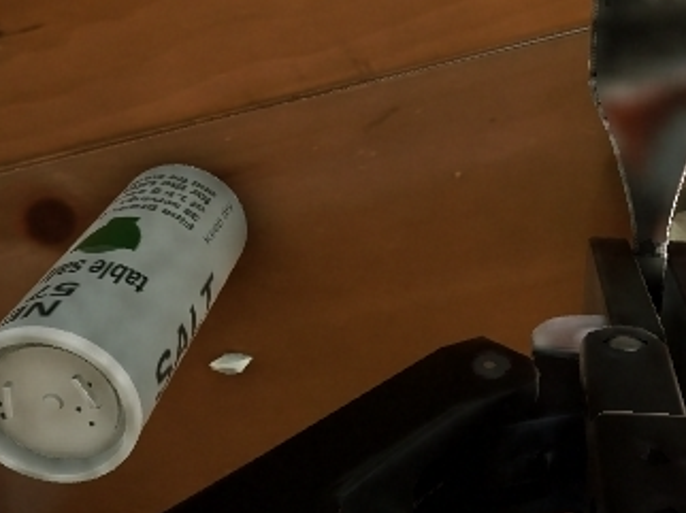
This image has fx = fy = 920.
[request] How far left/right must the TCP travel to sit in line with the white container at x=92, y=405 in meters? Reply in plain English.
[reply] From here, 0.116 meters to the left.
[request] How far does the hand need to go straight ahead to be even with the white container in meters? Reply in plain English.
[reply] Approximately 0.024 meters.
[request] In the end effector frame, what up/down move lines me up with the white container in meters? Reply in plain English.
[reply] I'd say 0.041 meters down.
